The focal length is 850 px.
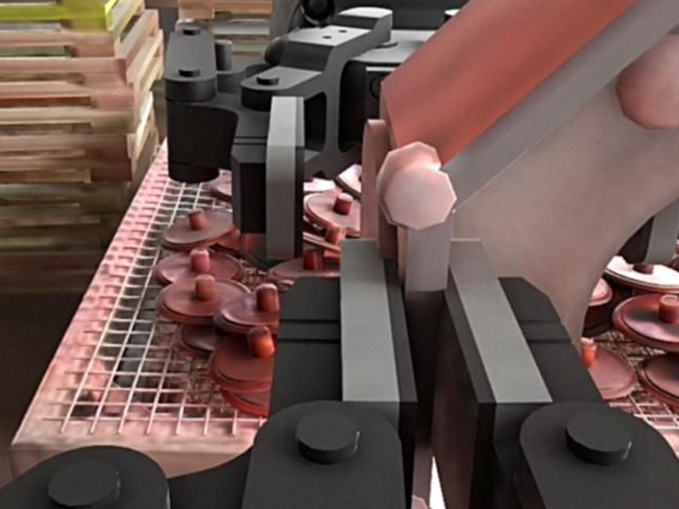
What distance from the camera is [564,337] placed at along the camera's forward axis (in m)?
0.094

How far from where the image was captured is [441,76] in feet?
0.342

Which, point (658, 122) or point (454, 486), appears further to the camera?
point (658, 122)

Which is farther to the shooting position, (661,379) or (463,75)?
(661,379)

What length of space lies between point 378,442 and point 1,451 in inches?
65.57

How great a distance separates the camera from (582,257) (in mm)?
131

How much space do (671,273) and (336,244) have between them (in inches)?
9.72

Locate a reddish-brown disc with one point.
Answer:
(192,229)

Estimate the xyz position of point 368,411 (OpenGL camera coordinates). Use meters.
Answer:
(0.002, -0.013, -0.073)

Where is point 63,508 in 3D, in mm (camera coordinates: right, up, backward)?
(-20, -18, -61)

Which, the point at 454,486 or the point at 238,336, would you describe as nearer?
the point at 454,486

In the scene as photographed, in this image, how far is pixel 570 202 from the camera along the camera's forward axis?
0.421ft

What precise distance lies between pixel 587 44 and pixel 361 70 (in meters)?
0.133

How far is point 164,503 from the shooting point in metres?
0.063

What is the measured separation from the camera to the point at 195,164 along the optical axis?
0.631 feet

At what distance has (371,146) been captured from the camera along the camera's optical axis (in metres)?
0.110

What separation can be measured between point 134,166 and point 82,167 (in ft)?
0.389

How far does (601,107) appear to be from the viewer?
121 mm

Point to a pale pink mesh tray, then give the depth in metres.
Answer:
(57, 419), 0.492 metres
